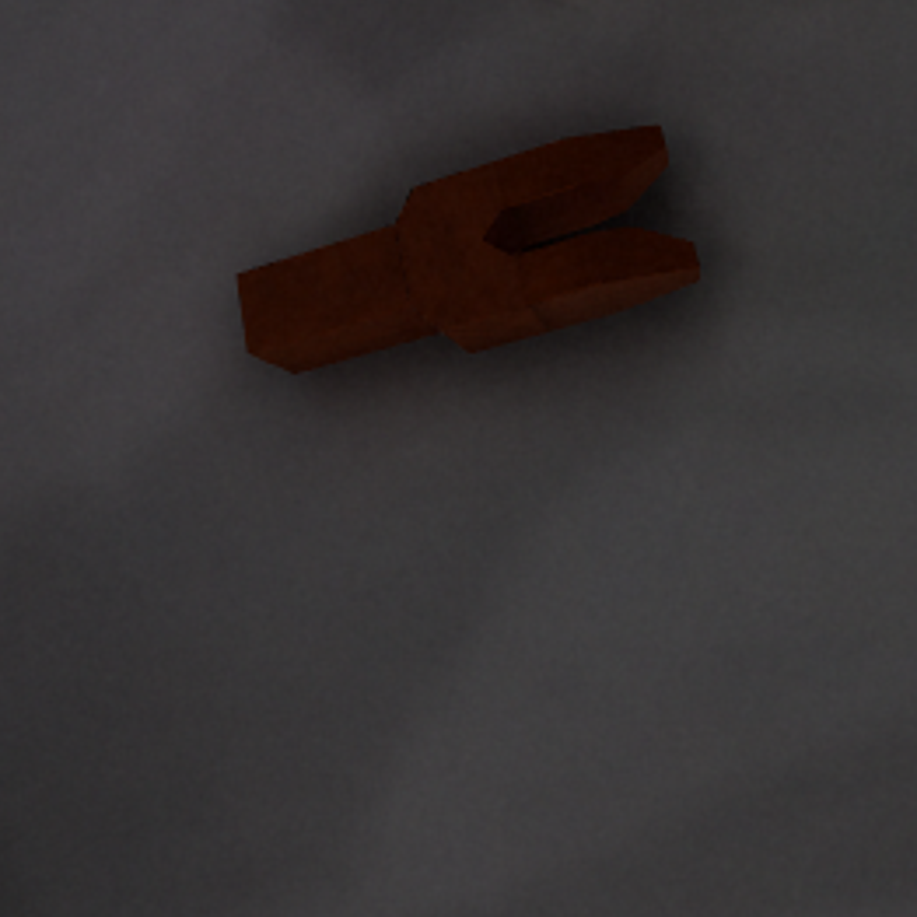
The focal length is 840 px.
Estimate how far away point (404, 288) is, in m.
0.128
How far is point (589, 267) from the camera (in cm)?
12.2
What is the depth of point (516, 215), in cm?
12.9
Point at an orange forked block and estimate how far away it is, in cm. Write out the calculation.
Position in the image: (369, 281)
Endpoints: (437, 178), (485, 349)
Apparent size = sqrt((485 - 437)^2 + (349 - 178)^2) = 178 px
True size ≈ 2.8 cm
Depth = focal length * true size / apparent size = 840 * 2.8 / 178 = 13.2 cm
